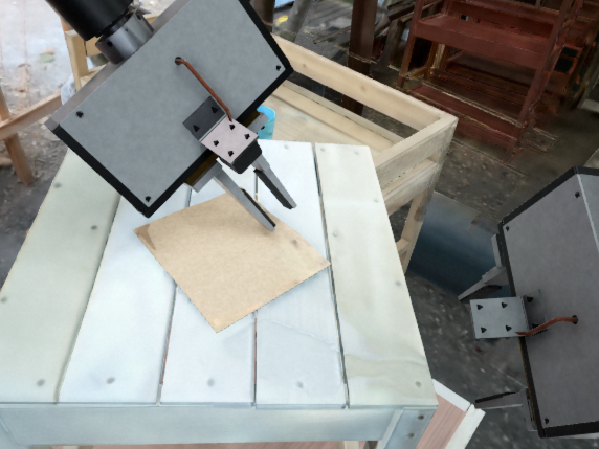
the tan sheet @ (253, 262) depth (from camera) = 16 inches
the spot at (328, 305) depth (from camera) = 16 inches
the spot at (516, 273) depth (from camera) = 14 inches
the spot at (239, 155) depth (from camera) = 14 inches
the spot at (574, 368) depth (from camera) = 12 inches
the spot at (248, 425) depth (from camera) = 14 inches
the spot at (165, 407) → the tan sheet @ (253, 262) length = 5 inches
